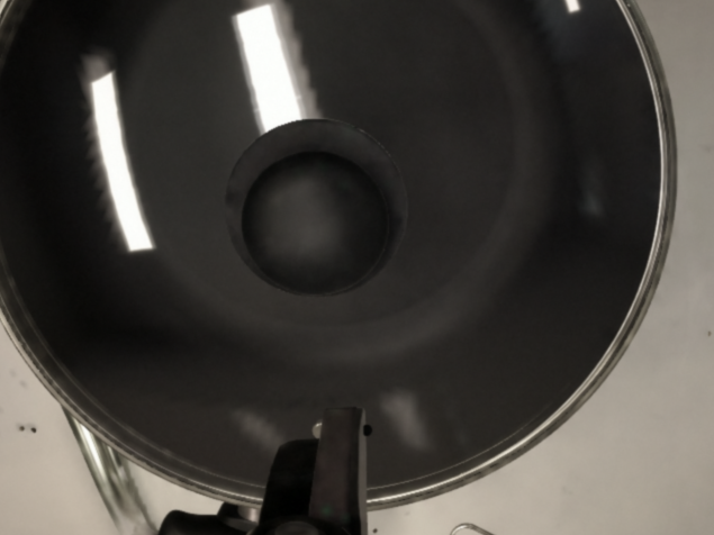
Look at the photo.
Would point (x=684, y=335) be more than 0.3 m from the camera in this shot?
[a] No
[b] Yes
[b] Yes
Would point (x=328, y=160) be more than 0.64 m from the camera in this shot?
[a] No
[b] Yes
[a] No
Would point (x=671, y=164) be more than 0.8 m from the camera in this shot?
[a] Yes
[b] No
[b] No
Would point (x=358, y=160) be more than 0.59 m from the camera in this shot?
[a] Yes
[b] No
[b] No
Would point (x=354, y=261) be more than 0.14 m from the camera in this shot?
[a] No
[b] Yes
[b] Yes
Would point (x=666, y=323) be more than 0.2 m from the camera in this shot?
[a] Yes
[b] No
[a] Yes
